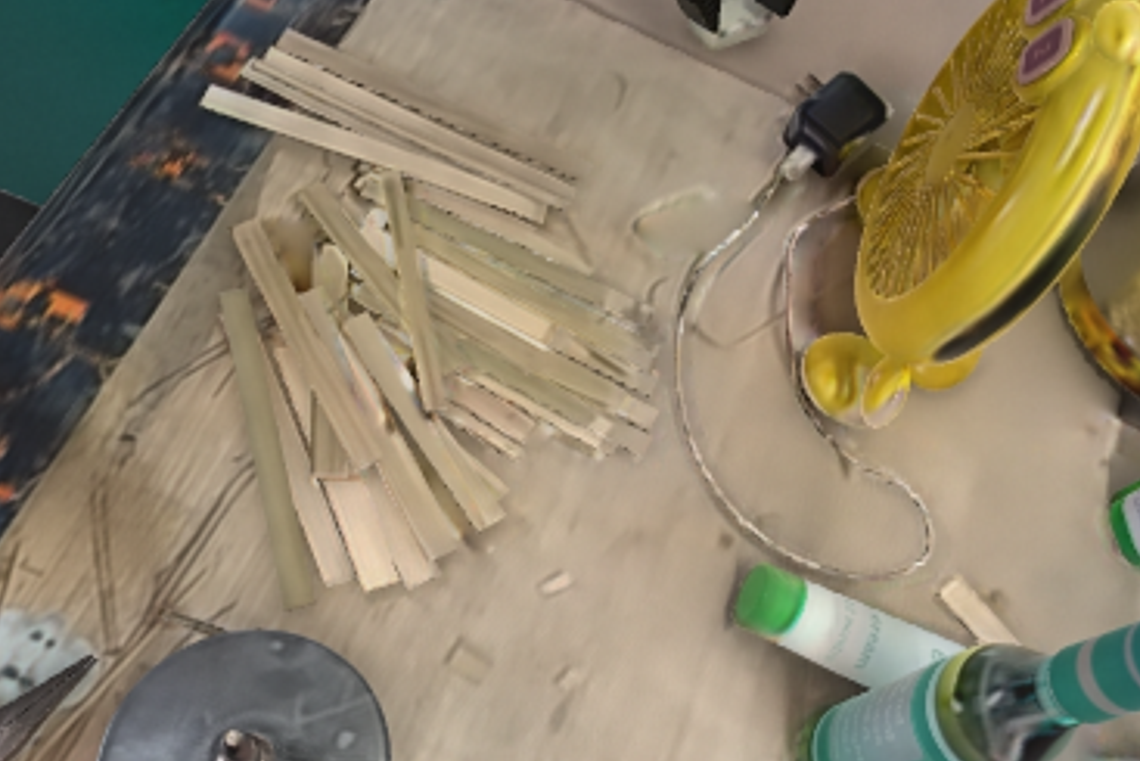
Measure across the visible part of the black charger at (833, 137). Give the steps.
Physical span ≈ 4.5 cm
Edges: (798, 102), (853, 157)
Span in the image = √((853 - 798)² + (157 - 102)²) = 78 px
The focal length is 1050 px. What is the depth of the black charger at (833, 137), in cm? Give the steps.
Distance from the camera = focal length × physical span / span in the image = 1050 × 4.5 / 78 = 60.6 cm
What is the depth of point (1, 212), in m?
0.846
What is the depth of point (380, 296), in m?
0.521
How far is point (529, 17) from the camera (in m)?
0.619
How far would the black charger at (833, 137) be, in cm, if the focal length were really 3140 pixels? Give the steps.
Distance from the camera = focal length × physical span / span in the image = 3140 × 4.5 / 78 = 181.2 cm
